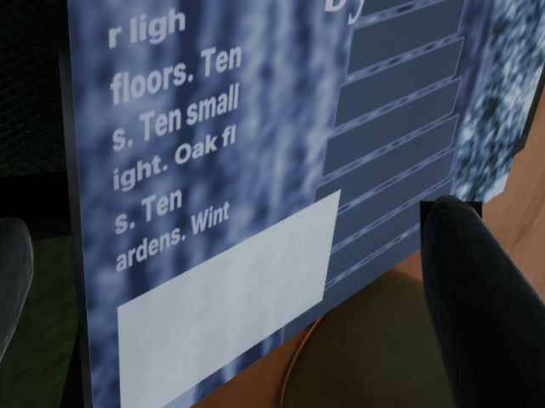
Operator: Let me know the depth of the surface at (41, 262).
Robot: 80.8 centimetres.
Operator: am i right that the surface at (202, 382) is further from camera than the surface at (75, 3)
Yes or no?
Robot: Yes
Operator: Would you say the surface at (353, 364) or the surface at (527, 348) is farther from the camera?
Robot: The surface at (353, 364) is more distant.
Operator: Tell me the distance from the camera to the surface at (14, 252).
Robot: 8.8 centimetres.
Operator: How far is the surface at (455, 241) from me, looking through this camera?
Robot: I'd say 9.2 centimetres.
